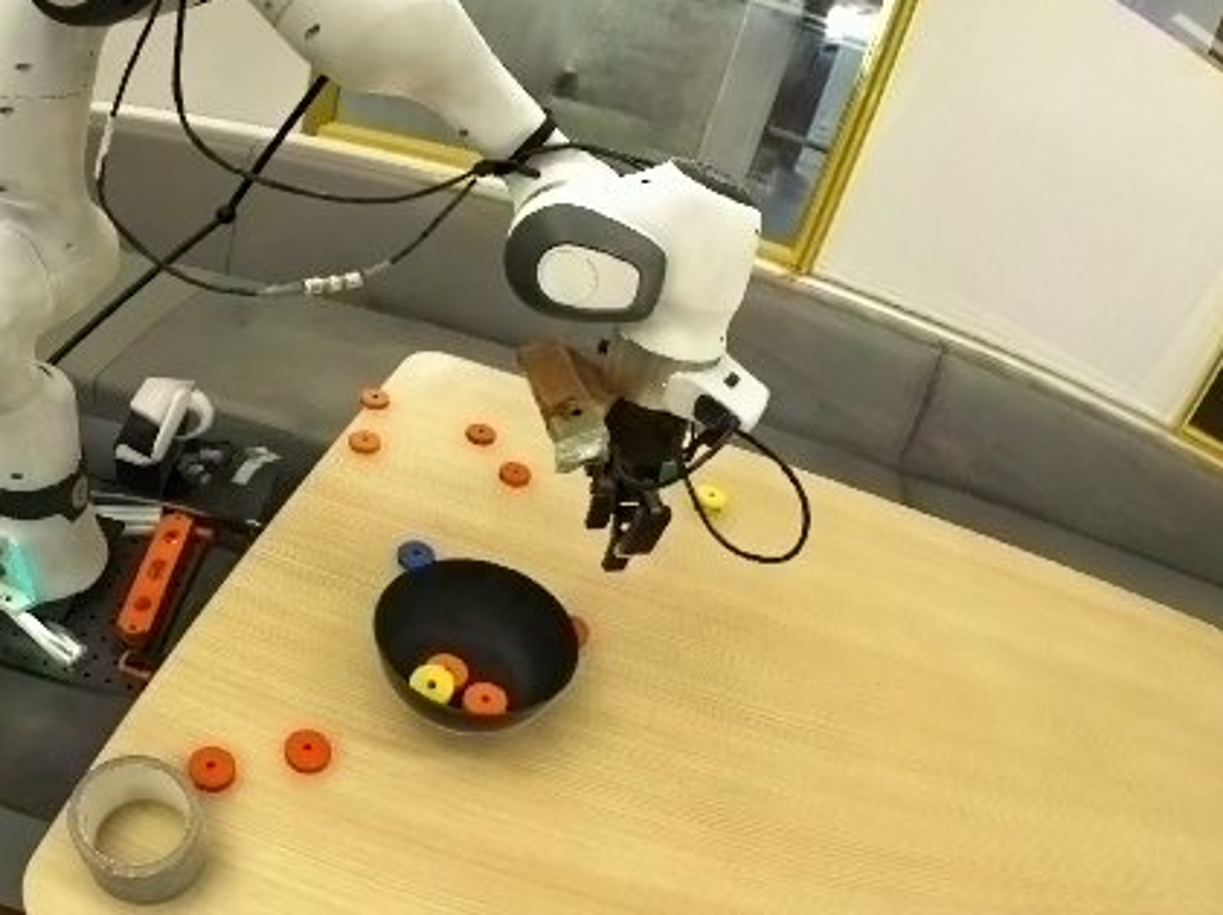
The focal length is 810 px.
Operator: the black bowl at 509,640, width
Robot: Approximately 6.7 inches
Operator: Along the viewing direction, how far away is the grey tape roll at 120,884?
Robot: Approximately 16.5 inches
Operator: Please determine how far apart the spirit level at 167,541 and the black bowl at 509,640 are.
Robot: Approximately 17.7 inches
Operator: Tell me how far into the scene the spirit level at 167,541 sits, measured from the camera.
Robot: Approximately 33.9 inches
